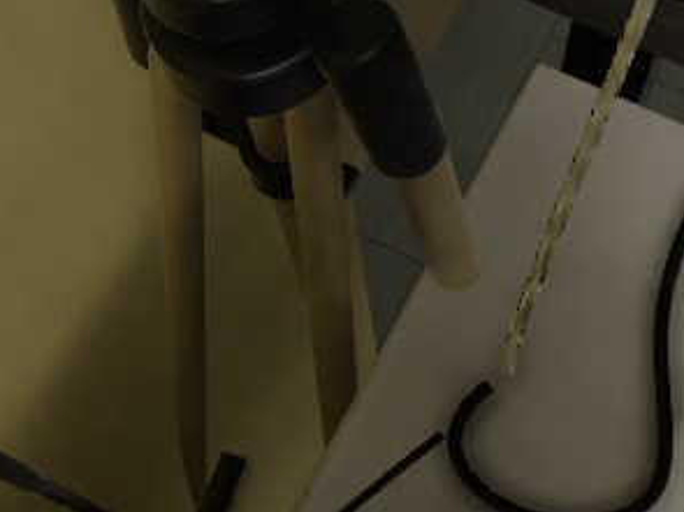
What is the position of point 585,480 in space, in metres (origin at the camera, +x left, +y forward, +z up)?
(-0.092, 0.403, -0.085)

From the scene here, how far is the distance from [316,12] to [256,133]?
3.18 inches

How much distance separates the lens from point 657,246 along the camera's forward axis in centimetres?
43.6

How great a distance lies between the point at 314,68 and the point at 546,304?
0.158 m

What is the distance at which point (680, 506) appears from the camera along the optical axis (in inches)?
15.63

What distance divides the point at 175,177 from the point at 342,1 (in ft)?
0.443

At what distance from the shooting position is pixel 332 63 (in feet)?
1.015

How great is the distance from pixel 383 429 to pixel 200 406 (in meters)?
0.236

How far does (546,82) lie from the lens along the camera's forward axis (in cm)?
46.8

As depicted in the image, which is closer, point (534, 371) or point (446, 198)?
point (446, 198)

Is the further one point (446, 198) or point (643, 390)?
point (643, 390)

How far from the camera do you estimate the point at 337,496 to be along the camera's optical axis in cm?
40.9

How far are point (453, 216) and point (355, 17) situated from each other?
9.9 centimetres

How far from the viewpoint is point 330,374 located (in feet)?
1.523

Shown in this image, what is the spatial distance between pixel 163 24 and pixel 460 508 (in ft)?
0.672

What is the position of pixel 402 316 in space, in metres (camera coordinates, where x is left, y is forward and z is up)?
(-0.024, 0.434, -0.024)

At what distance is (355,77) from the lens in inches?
12.25

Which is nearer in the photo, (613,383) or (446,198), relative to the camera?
(446,198)

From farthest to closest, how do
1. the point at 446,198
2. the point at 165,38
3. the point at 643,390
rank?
the point at 643,390 → the point at 446,198 → the point at 165,38

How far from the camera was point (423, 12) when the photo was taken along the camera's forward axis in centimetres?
121.7

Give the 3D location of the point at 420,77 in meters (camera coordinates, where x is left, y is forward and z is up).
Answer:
(-0.024, 0.330, 0.054)

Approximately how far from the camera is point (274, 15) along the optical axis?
0.309 metres

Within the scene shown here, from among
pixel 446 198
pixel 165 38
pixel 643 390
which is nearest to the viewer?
pixel 165 38
